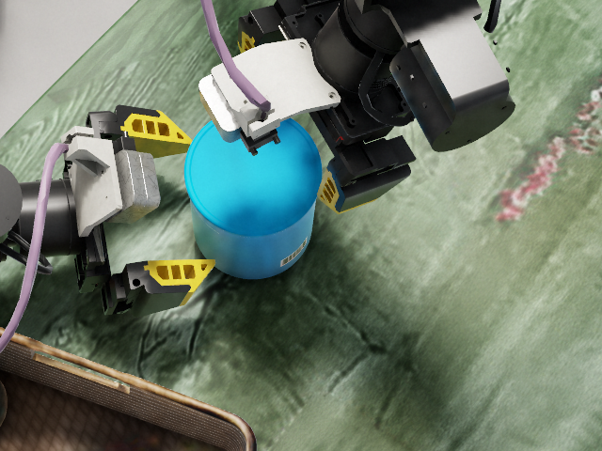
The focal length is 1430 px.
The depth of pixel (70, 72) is 118.8 cm.
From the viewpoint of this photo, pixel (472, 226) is 115.5 cm away.
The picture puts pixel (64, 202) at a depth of 103.4 cm.
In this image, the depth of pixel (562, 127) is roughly 118.7 cm.
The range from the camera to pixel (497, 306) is 113.3 cm.
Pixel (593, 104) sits 119.5 cm from the camera.
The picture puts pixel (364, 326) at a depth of 112.4 cm.
